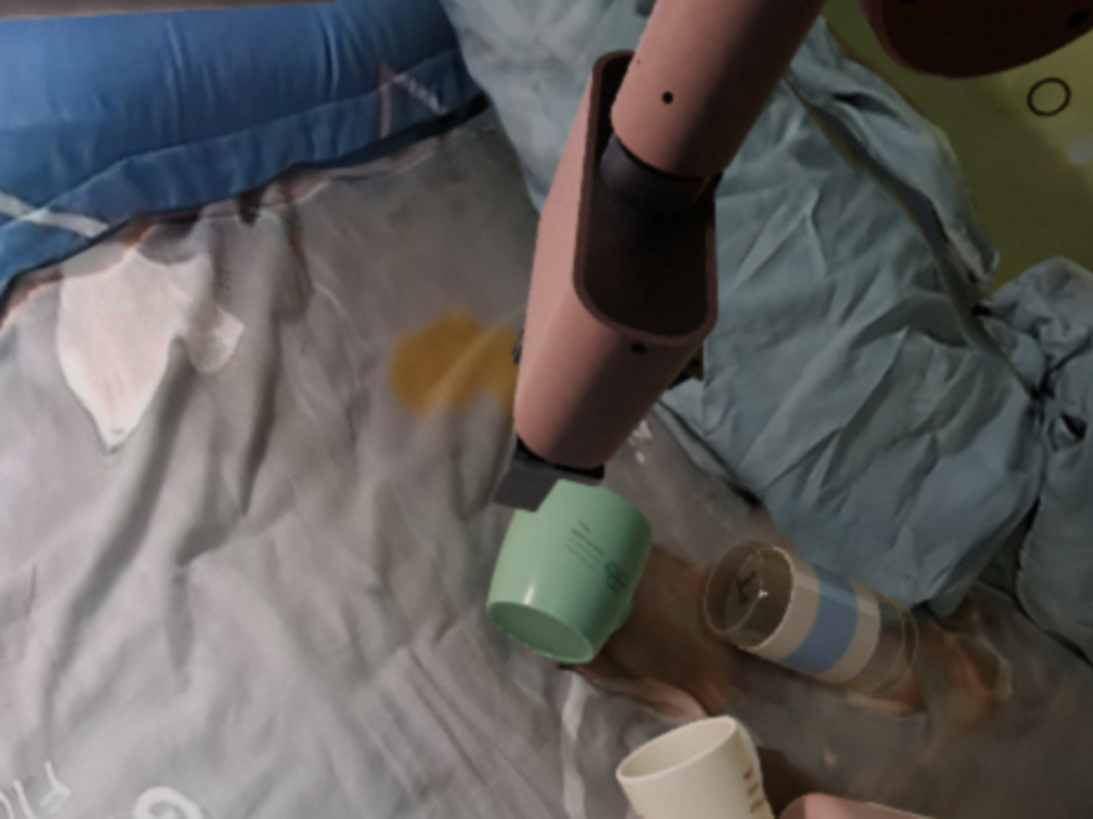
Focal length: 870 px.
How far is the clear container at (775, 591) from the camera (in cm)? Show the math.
Actual span ≈ 7.2 cm
Opposite edges: (792, 667), (830, 571)
Span in pixels = √((830 - 792)² + (667 - 571)²) = 103 px
Distance from the camera = focal length · actual span / span in pixels = 870 · 7.2 / 103 = 60.8 cm
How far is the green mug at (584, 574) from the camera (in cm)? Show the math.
Actual span ≈ 8.5 cm
Opposite edges: (502, 547), (632, 591)
Span in pixels = √((632 - 502)² + (591 - 547)²) = 137 px
Distance from the camera = focal length · actual span / span in pixels = 870 · 8.5 / 137 = 54.0 cm
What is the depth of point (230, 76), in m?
0.60
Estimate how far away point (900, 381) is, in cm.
67.4
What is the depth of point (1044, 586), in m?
0.72
